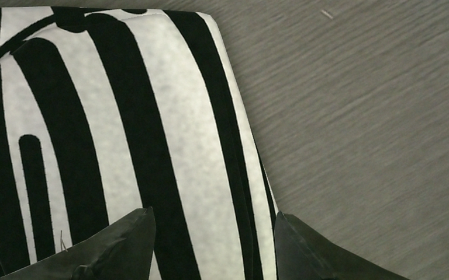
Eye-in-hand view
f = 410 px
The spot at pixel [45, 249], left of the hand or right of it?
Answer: left
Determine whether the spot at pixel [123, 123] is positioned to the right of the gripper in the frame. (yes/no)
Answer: No.
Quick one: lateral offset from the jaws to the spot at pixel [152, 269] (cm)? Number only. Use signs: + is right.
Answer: -3.1
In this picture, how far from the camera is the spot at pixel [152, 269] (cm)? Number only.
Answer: 20.0
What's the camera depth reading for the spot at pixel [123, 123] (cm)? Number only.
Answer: 19.6
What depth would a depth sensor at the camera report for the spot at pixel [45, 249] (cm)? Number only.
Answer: 19.2
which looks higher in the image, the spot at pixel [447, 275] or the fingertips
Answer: The fingertips.
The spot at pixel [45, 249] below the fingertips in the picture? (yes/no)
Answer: Yes.
